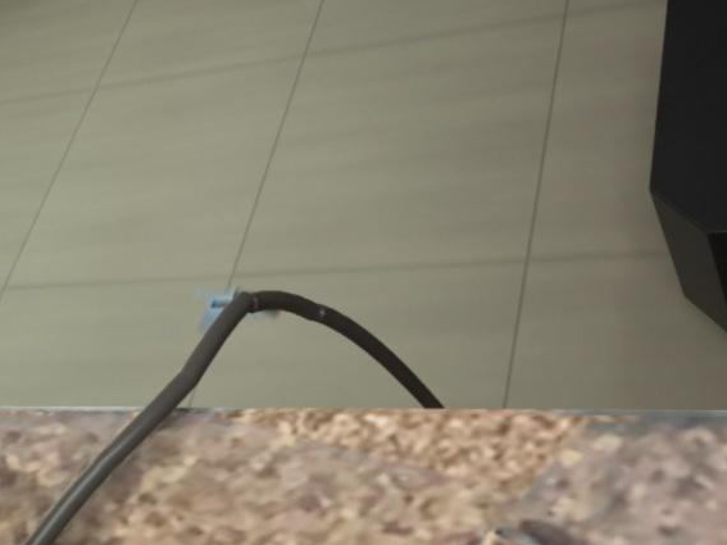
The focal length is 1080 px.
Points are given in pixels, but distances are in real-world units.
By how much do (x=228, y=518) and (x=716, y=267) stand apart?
0.916 m

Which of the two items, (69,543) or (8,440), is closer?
(69,543)

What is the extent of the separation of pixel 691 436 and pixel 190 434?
142 millimetres

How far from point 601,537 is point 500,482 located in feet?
0.095

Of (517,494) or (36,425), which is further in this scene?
(36,425)

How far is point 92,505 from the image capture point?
1.040 ft

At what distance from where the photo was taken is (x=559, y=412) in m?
0.274

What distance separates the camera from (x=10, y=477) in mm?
337

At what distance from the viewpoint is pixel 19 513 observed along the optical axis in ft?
1.072

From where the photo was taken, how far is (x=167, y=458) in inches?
12.44

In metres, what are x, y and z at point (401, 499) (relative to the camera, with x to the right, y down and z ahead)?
(0.010, 0.058, 0.278)

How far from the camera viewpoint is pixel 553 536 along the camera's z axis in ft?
0.841

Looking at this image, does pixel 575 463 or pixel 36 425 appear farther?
pixel 36 425

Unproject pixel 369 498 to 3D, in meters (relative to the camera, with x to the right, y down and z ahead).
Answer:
(0.002, 0.058, 0.282)

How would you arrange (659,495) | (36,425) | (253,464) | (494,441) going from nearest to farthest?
1. (659,495)
2. (494,441)
3. (253,464)
4. (36,425)

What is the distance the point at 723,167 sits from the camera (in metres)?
1.108

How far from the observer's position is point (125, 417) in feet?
1.089

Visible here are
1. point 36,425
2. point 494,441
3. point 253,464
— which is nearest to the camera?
point 494,441

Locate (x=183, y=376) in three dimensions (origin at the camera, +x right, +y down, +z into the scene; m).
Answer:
(-0.052, 0.030, 0.310)

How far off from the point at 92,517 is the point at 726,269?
0.923 meters

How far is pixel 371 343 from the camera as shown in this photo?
1.294ft

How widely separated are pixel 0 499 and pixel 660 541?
0.654ft

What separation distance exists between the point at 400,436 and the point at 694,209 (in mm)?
874
